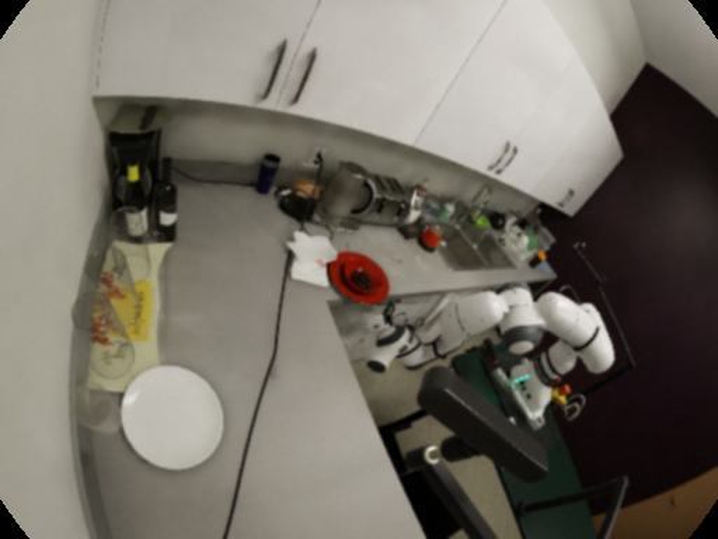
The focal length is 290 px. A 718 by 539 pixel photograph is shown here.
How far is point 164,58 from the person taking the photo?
46.2 cm

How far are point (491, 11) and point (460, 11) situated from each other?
0.13m

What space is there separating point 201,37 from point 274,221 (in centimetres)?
76.9

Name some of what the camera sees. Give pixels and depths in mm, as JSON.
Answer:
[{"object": "blue travel mug", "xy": [264, 177], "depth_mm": 1158}, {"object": "white plate", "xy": [192, 416], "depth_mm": 570}, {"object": "overhead cabinet door", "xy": [492, 115], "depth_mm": 986}, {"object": "clear glass container", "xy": [112, 357], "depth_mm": 470}]

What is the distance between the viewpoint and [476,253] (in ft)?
5.87

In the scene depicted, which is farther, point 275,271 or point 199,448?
point 275,271

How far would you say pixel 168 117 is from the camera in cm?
76.5

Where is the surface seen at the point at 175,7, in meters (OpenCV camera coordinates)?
(-0.411, -0.587, 0.376)

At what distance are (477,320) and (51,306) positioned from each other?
3.272 ft

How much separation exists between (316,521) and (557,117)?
184.4 centimetres

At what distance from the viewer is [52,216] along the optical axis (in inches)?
14.02

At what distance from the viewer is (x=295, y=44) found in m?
0.58

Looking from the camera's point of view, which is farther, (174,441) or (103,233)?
(103,233)

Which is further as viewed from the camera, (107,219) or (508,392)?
(508,392)

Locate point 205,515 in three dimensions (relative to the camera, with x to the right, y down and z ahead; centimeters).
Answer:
(-34.3, 54.9, 42.6)

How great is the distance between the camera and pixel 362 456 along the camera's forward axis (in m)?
0.69

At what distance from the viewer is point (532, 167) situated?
136.3 centimetres

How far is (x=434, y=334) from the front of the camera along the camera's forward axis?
2.09 metres
